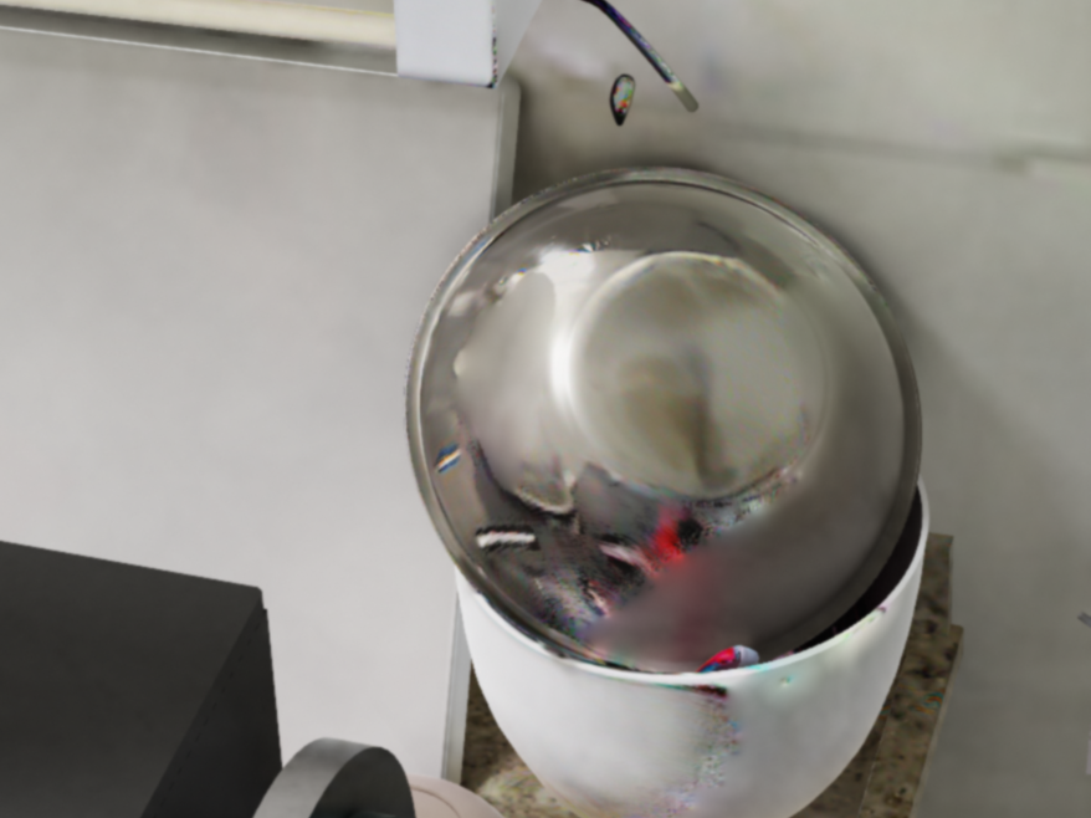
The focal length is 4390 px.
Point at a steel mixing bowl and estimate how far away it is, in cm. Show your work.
Position in the image: (748, 420)
Edge pixels: (404, 419), (921, 419)
Span in pixels = 921 − 404 = 517 px
Actual span ≈ 24.5 cm
Distance = focal length × actual span / span in pixels = 4390 × 24.5 / 517 = 208.0 cm
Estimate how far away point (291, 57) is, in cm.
210.5
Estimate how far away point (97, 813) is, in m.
1.199
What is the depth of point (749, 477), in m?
1.967
